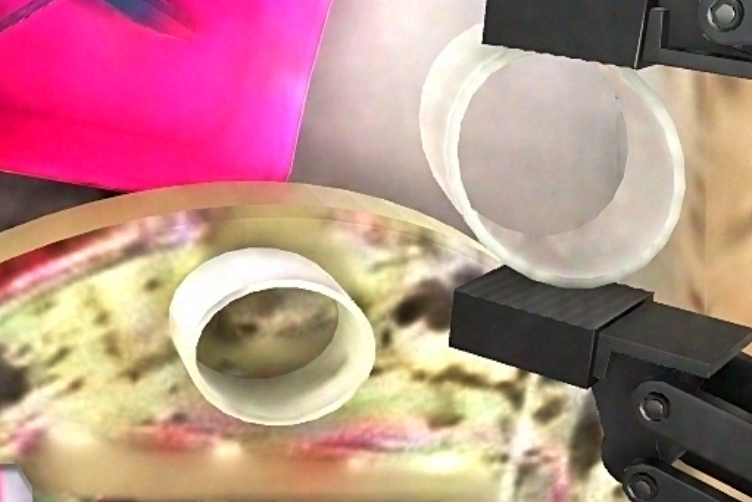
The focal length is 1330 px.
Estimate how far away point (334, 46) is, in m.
0.285
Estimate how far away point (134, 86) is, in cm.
27.5
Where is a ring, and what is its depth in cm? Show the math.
Location: (275, 398)
Edge pixels: (212, 259), (327, 413)
Apparent span = √((327 − 212)² + (413 − 259)²) = 192 px
Real span ≈ 3.5 cm
Distance from the camera = focal length × real span / apparent span = 1330 × 3.5 / 192 = 24.2 cm
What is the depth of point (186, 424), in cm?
25.3
